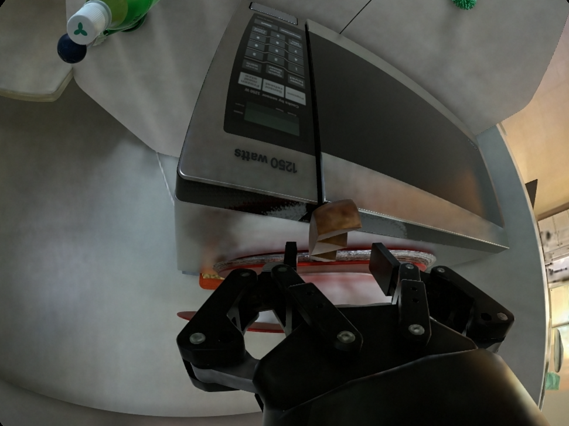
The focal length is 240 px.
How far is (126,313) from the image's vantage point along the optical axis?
1.454ft

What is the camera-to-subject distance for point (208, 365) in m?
0.07

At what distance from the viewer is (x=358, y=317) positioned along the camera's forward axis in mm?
87

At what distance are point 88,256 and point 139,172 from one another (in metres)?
0.25

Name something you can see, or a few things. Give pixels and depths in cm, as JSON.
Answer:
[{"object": "silver microwave", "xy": [241, 183], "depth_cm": 13.7}, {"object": "small brown wooden block", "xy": [343, 214], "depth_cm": 13.5}, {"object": "green spiky ball", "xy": [462, 2], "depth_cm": 17.4}]

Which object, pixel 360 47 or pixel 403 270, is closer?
pixel 403 270

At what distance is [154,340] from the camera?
455mm

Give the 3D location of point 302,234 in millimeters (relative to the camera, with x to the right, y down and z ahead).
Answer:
(16, 19, 211)

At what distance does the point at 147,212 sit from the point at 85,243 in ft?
0.60

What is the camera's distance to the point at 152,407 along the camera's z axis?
1.262 feet

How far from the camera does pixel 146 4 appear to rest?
0.13m

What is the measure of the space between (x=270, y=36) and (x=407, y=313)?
0.26 m

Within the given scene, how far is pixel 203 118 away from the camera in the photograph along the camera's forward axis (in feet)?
0.46

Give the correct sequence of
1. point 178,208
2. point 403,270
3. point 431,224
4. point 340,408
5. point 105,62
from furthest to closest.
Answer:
point 105,62
point 431,224
point 178,208
point 403,270
point 340,408

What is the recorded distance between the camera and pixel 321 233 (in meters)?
0.14

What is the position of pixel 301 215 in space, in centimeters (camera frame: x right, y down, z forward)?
(1.2, 0.2, 17.2)

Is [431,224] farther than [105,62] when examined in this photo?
No

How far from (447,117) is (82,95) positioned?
3.158ft
